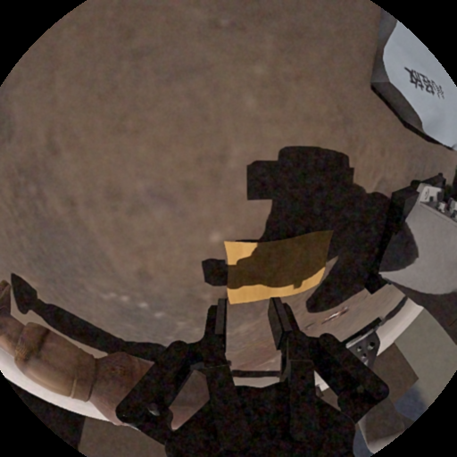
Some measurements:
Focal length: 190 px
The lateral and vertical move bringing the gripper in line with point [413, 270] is 0.210 m to the right and 0.008 m up.
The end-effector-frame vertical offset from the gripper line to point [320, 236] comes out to 0.043 m up.
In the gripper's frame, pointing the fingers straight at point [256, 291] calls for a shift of 0.012 m to the right and 0.011 m down.
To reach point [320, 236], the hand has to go right.
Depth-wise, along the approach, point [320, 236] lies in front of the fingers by 0.044 m.
